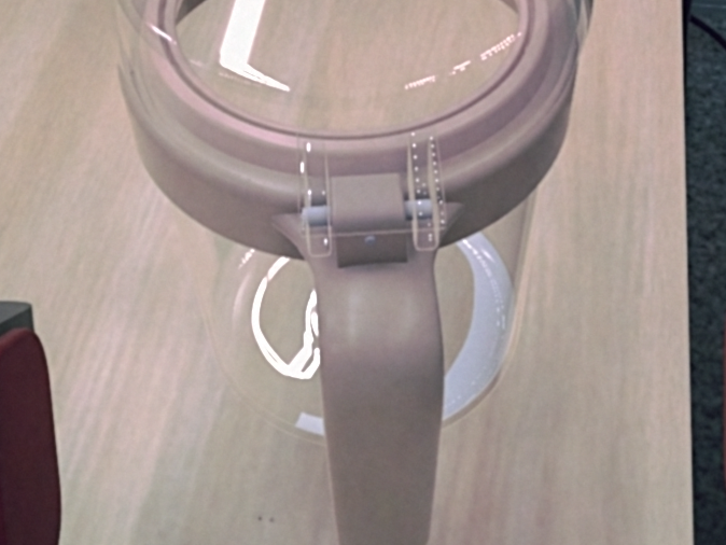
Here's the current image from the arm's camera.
Prompt: what depth is the clear glass jar at pixel (402, 163) at
Answer in inches.
Response: About 5.1 in.

Prompt: For this image, is the spot at (325, 379) less than 3 in away from the camera?
Response: Nope.

Prompt: The spot at (488, 173) or the spot at (15, 501), farther from camera?
Response: The spot at (488, 173).

